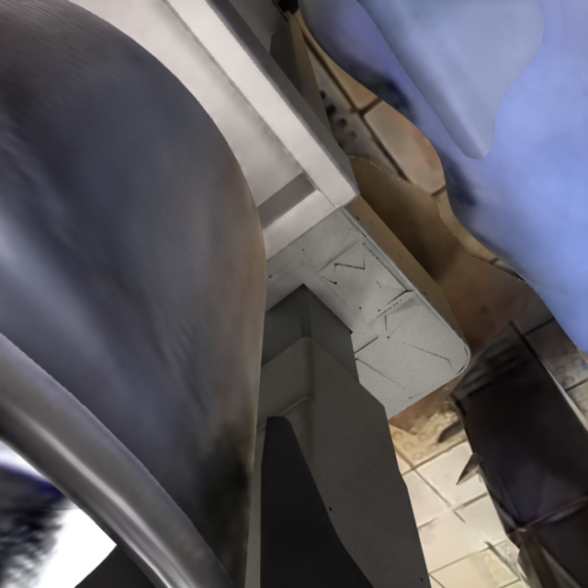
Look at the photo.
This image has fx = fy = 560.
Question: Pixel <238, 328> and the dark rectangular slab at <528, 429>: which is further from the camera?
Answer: the dark rectangular slab at <528, 429>

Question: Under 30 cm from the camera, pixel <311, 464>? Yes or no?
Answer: no

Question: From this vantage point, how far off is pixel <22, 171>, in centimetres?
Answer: 5.8 cm

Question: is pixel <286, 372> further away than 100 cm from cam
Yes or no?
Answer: no

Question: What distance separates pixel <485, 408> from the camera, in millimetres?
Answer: 1232 mm

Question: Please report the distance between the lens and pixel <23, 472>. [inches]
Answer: 6.3 in

